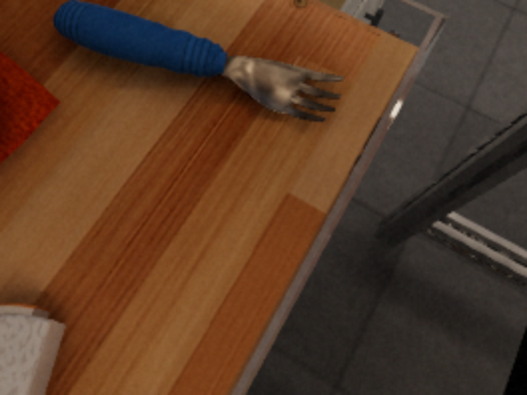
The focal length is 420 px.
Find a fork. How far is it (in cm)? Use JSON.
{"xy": [264, 76], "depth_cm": 19.9}
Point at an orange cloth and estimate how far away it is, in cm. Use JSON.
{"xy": [12, 124], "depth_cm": 18.6}
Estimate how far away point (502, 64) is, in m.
0.89
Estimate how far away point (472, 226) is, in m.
0.61
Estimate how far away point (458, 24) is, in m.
0.92
